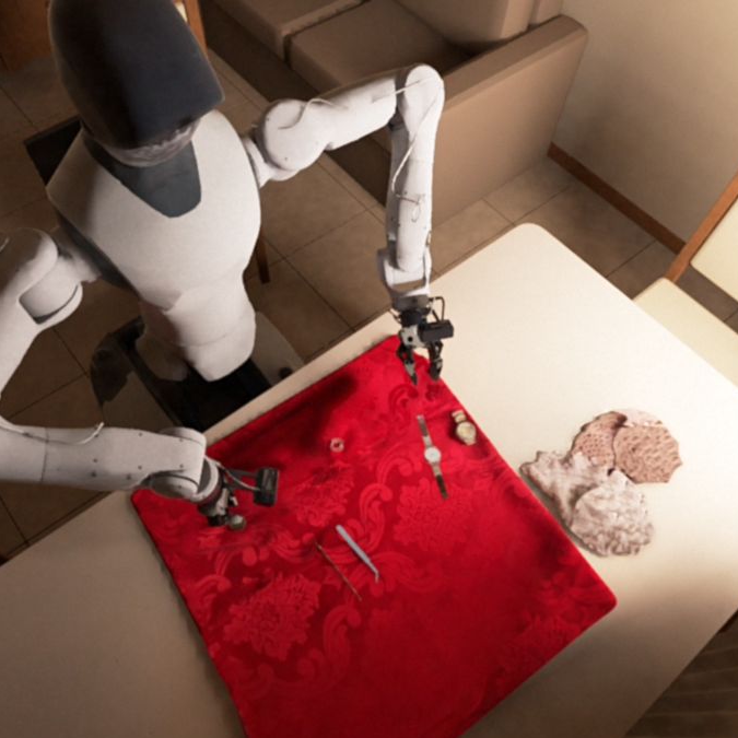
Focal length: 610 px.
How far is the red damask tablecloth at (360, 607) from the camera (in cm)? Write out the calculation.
True span ≈ 76.6 cm
Endpoints: (226, 436), (460, 735)
Span in the image = √((460 - 226)² + (735 - 436)²) = 380 px
Depth = focal length · true span / span in the image = 610 · 76.6 / 380 = 123.0 cm
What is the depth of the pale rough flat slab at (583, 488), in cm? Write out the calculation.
True span ≈ 27.9 cm
Endpoints: (546, 451), (642, 547)
Span in the image = √((642 - 546)² + (547 - 451)²) = 136 px
Depth = focal length · true span / span in the image = 610 · 27.9 / 136 = 125.1 cm
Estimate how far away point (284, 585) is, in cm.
122.6
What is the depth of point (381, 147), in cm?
247.1
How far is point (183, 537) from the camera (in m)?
1.26
